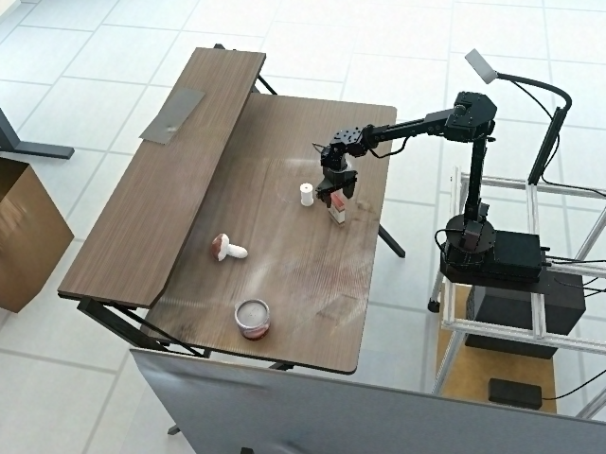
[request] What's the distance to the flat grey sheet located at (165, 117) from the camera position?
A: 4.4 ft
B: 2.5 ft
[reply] A
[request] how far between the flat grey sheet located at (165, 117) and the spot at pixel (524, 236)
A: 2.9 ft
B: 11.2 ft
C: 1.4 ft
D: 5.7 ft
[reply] A
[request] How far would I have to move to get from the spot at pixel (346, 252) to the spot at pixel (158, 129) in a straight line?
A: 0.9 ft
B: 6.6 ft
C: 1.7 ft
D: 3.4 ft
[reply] C
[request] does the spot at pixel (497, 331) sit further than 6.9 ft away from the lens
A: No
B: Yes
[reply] A
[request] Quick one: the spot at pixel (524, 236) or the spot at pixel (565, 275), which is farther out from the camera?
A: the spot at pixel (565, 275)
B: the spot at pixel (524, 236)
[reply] A
